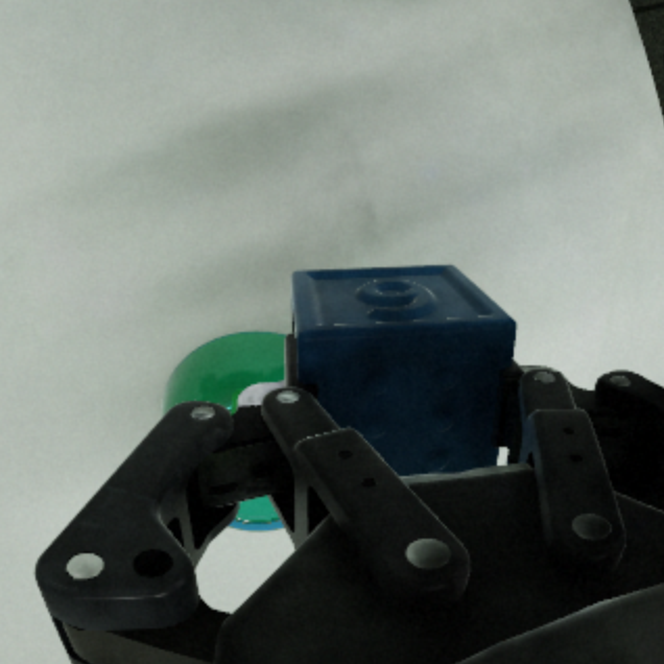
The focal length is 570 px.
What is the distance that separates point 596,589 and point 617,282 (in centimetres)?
40.6

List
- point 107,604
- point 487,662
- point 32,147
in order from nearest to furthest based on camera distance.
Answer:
point 487,662 → point 107,604 → point 32,147

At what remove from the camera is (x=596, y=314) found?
1.409 ft

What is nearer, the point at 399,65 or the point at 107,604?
the point at 107,604

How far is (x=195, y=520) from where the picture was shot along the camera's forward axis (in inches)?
4.58

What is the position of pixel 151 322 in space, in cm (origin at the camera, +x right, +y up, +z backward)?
(-12.9, 0.5, -39.5)

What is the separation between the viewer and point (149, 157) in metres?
0.349

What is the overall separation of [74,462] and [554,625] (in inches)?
18.39

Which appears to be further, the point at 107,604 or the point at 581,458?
the point at 581,458

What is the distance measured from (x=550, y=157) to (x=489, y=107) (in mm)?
60

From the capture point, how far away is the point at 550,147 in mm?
373

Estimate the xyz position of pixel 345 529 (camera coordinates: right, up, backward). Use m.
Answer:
(0.002, -0.030, -0.083)

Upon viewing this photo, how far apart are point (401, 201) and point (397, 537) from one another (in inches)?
12.87

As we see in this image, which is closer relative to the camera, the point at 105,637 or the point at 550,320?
the point at 105,637

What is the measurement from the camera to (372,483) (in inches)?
3.49

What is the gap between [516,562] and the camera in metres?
0.078

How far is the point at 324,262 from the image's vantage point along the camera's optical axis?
1.279 ft

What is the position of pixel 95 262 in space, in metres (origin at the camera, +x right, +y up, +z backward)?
(-0.166, 0.046, -0.373)

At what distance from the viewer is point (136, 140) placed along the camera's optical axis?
344 millimetres

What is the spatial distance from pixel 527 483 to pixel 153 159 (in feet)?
1.078

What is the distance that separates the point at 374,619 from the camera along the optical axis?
6.9cm

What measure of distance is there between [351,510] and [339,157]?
314 mm

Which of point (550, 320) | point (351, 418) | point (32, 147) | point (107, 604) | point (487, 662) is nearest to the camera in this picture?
point (487, 662)
